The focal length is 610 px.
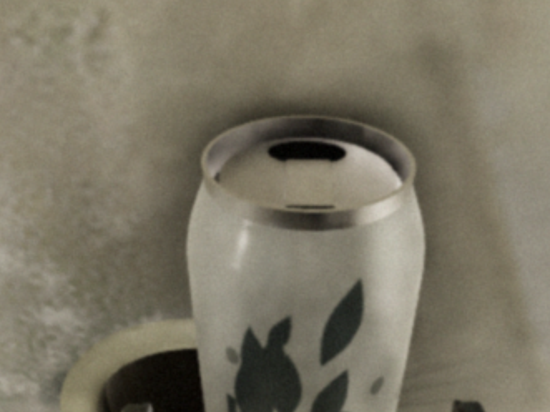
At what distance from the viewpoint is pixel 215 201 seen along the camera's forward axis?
113 mm

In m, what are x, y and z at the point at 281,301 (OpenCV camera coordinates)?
(0.001, 0.017, 0.108)

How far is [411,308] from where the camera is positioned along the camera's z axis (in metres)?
0.123

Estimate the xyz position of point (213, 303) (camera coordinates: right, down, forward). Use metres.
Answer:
(-0.012, 0.019, 0.117)

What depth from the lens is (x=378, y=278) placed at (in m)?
0.110

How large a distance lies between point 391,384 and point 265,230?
5.1 centimetres

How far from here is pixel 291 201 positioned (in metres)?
0.109

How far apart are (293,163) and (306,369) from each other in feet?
0.133

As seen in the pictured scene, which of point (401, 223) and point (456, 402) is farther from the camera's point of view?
point (456, 402)

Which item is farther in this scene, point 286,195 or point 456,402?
point 456,402

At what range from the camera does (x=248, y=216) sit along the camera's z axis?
10.7 centimetres

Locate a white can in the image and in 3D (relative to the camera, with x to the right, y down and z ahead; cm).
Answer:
[284, 191], at (0.2, -0.3, 11.3)

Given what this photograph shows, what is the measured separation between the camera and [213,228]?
113mm

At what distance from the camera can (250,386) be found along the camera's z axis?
0.400ft

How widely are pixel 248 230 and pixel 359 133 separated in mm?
41

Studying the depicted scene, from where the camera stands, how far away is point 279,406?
122 mm

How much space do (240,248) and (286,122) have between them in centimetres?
4.0
